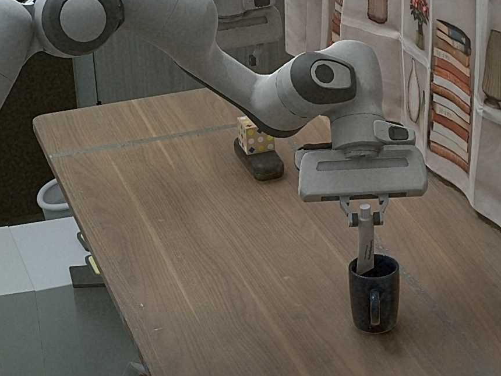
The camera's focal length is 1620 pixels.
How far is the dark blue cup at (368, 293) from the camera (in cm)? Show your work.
Real size ≈ 7.9 cm
Opposite edges: (349, 293), (399, 293)
Size in the image = 399 - 349 = 50 px
Depth = focal length × real size / size in the image = 1620 × 7.9 / 50 = 256.0 cm
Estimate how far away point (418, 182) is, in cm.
251.2
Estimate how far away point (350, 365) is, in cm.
249.9
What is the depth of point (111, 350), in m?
4.051
